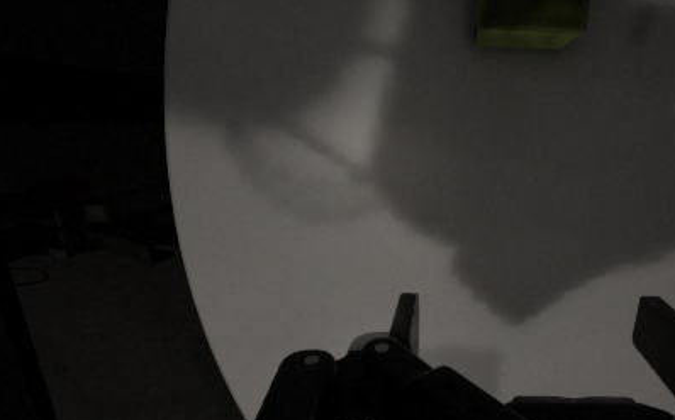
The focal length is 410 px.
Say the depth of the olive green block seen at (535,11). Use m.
0.200
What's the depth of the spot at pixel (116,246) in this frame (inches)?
15.3
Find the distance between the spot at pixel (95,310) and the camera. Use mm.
1346
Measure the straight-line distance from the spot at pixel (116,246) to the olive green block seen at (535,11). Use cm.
35.4
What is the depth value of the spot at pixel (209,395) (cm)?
132.9
